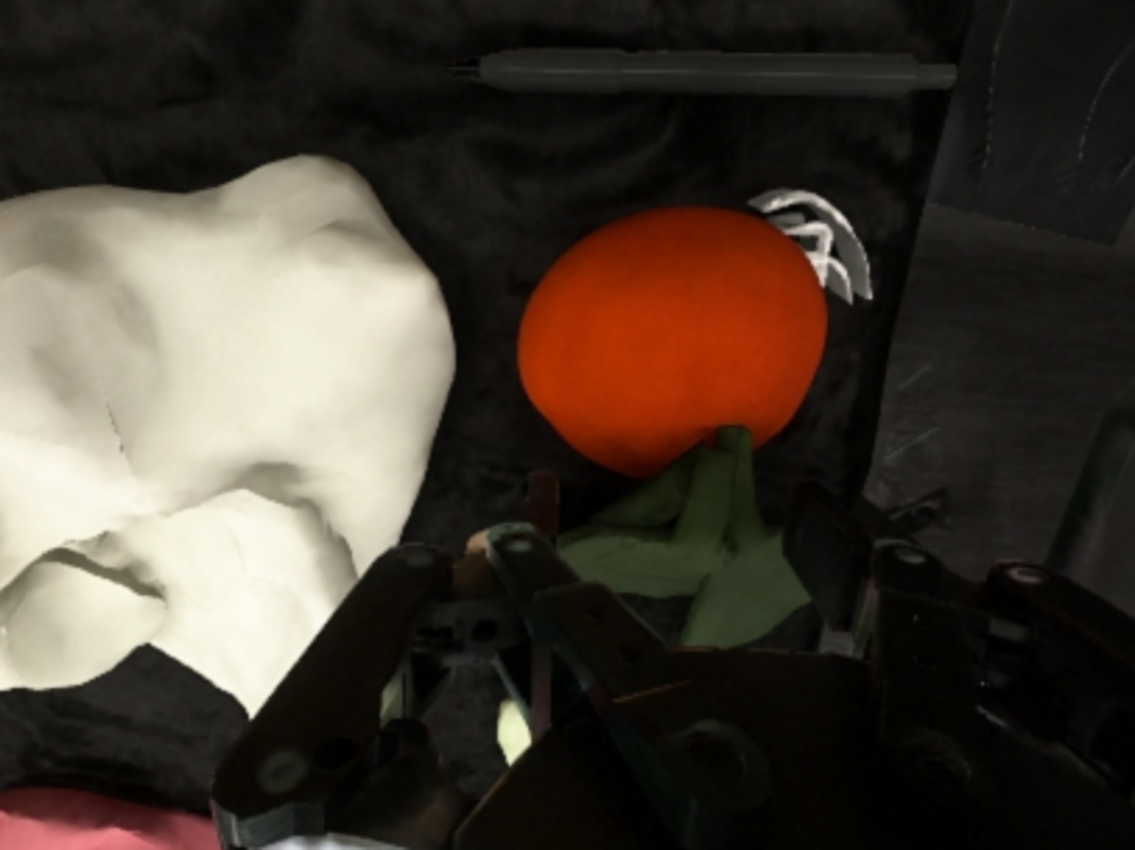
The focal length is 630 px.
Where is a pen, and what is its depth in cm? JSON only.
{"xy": [742, 82], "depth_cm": 17.6}
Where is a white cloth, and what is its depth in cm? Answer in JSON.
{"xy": [244, 390], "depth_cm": 16.5}
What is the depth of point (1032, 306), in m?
1.080
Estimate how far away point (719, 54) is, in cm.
17.4
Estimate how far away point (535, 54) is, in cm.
17.4
